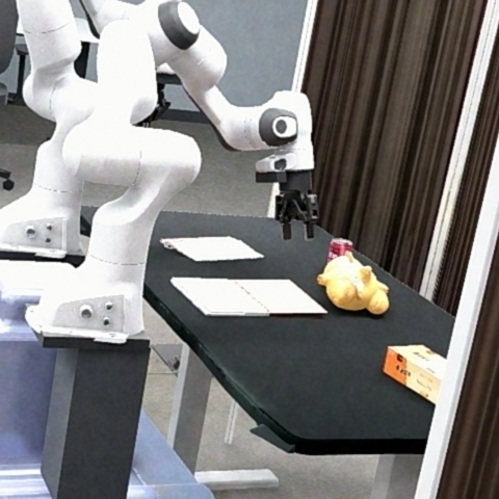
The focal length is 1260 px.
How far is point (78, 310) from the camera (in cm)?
232.1
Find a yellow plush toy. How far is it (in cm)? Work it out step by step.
Position in the image: (358, 287)
Opposite edges: (337, 306), (371, 272)
Size in the image = sqrt((371 - 337)^2 + (306 - 272)^2) = 48 px
Actual size ≈ 11.1 cm
Distance = focal length * actual size / size in the image = 1260 * 11.1 / 48 = 291.4 cm
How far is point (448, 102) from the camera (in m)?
3.533
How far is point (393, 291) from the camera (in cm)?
303.4
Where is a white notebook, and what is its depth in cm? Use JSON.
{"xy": [240, 256], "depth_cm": 307.8}
